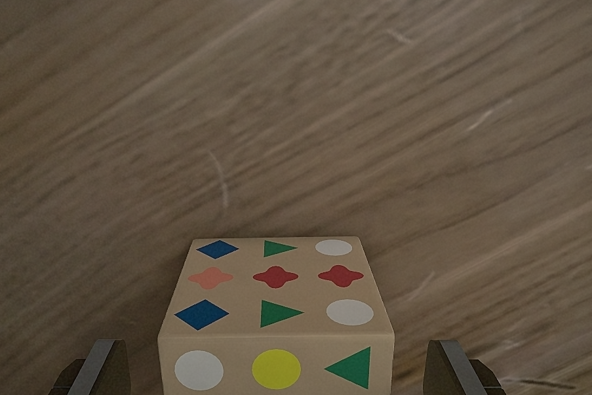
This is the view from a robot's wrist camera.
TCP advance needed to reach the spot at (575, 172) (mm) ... 31
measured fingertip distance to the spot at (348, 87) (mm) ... 82
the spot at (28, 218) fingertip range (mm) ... 94
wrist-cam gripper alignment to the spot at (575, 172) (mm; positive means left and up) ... [-97, +46]
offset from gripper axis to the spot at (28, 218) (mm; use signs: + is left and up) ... [+83, +30]
